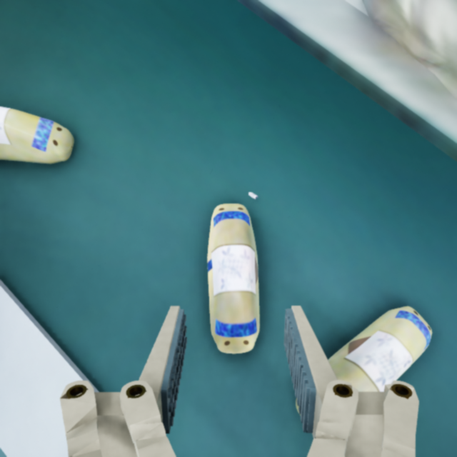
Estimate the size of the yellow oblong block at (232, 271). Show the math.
Actual size: about 8.8 cm
Endpoints: (230, 203), (235, 353)
Size in the image = sqrt((235 - 230)^2 + (353 - 203)^2) = 150 px
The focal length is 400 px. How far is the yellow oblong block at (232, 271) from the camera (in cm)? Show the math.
Distance = focal length * actual size / size in the image = 400 * 8.8 / 150 = 23.5 cm
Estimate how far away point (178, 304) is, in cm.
24.5
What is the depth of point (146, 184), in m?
0.272
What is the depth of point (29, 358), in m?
0.223
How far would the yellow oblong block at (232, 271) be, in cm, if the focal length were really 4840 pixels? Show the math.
Distance = focal length * actual size / size in the image = 4840 * 8.8 / 150 = 283.9 cm
